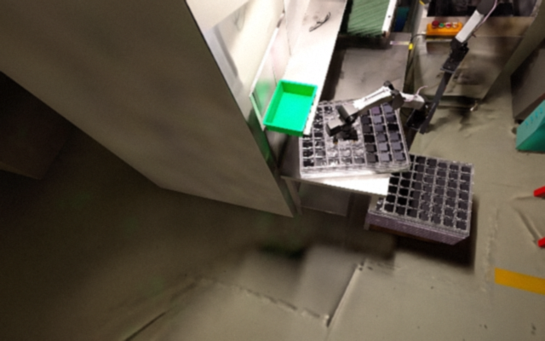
Of the green plastic bin near (290, 113) and pixel (141, 153), the more distant from the viewpoint is pixel (141, 153).
From the lens, pixel (470, 150) is about 2.31 m away.
Between pixel (500, 176) and the green plastic bin near (290, 113), the distance is 1.86 m.
Pixel (500, 176) is at a depth of 2.18 m.
Seen from the camera, pixel (265, 324) lies at a depth of 2.06 m.
The camera sees pixel (297, 282) at a depth of 2.14 m.
